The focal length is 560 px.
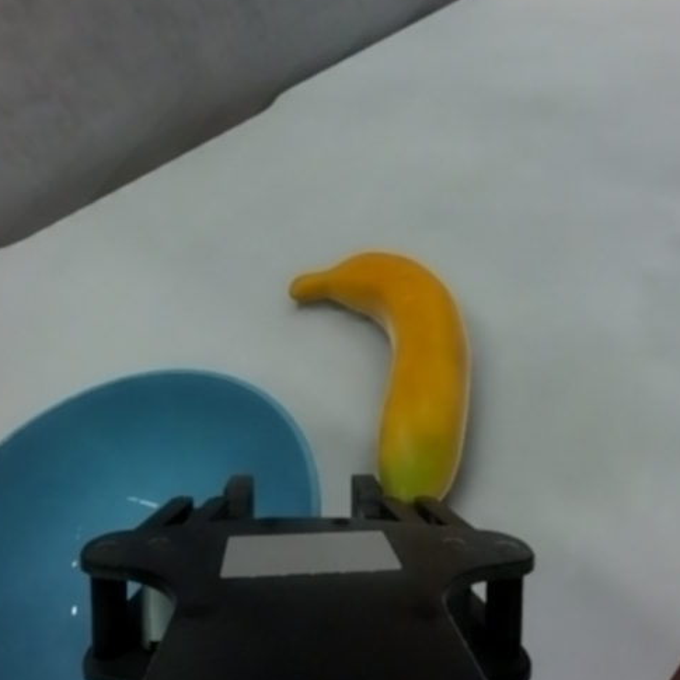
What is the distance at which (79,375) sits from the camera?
0.36 metres

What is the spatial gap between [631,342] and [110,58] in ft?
1.76

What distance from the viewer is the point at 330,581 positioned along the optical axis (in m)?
0.10

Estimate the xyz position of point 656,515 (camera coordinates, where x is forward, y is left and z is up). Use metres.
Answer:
(0.232, -0.126, -0.071)

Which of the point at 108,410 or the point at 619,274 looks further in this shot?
the point at 619,274

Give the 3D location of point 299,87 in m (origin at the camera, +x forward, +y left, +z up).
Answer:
(0.701, 0.052, 0.306)

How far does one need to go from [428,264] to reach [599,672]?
0.25 meters

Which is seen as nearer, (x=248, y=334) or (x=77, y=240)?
(x=248, y=334)

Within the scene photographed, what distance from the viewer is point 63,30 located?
521 mm

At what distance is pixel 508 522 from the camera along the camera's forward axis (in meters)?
0.24

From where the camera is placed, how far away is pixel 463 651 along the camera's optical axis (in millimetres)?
75

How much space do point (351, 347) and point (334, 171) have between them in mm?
235

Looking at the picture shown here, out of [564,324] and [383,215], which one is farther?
[383,215]

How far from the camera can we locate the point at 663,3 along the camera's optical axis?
0.67 m

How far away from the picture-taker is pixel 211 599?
0.09m

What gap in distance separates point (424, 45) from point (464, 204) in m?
0.39

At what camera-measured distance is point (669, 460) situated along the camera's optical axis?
0.820ft
